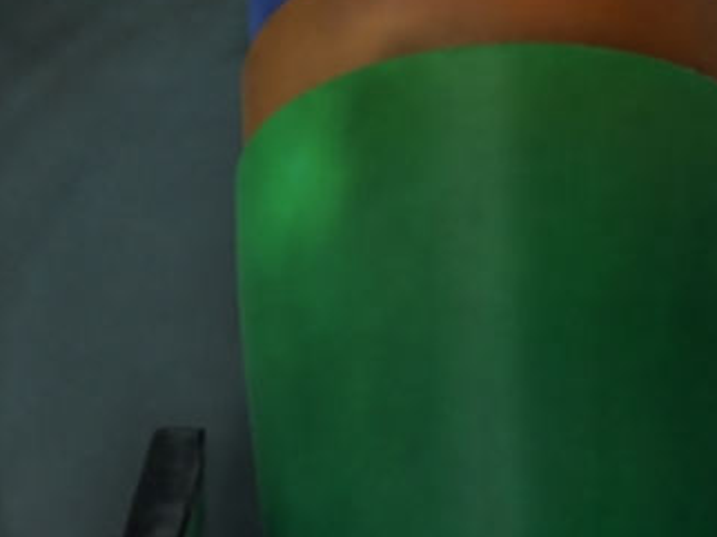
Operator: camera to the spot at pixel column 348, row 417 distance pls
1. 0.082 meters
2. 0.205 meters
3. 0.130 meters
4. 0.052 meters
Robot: 3
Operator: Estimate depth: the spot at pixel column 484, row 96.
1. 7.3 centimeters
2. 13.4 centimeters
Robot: 2
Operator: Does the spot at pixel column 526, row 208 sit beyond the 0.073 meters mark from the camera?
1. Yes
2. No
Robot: 1
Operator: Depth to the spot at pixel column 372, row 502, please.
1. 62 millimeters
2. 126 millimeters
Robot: 2
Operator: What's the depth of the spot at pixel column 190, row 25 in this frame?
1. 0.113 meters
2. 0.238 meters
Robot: 2
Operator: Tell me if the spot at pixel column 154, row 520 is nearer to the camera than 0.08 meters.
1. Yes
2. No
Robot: 2
